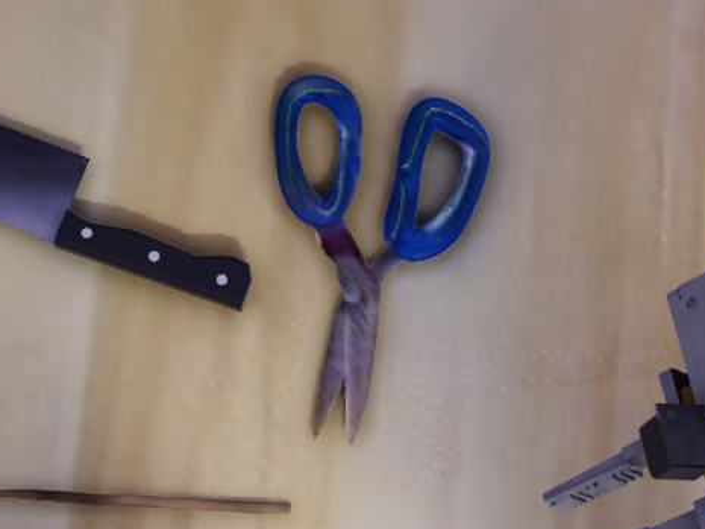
[request] Roughly how far is the spot at column 354, row 314 from the blue handled scissors seen at column 340, row 355 in the actual scene? In m, please.
[reply] 0.02
[request] Give me the direct distance from the spot at column 322, row 405 to the spot at column 364, row 373. In m, please.
[reply] 0.03
[request] Looking at this photo, what's the depth of the blue handled scissors seen at column 340, row 355? In m, please.
[reply] 1.23
[request] How far off is the spot at column 55, row 191 from whoever took this picture? In m, please.
[reply] 1.24
[request] Using depth, how far is the spot at column 308, row 196 from the spot at column 244, row 276? In m, please.
[reply] 0.06
[request] Next, the distance between the spot at column 55, row 191 and the spot at column 285, row 510. In m, please.
[reply] 0.20
[request] Compute the depth of the spot at column 322, row 405 in camera coordinates. In m, please.
[reply] 1.22
[request] Is the spot at column 285, row 510 nearer than 2.7 m to the camera or not?
[reply] Yes
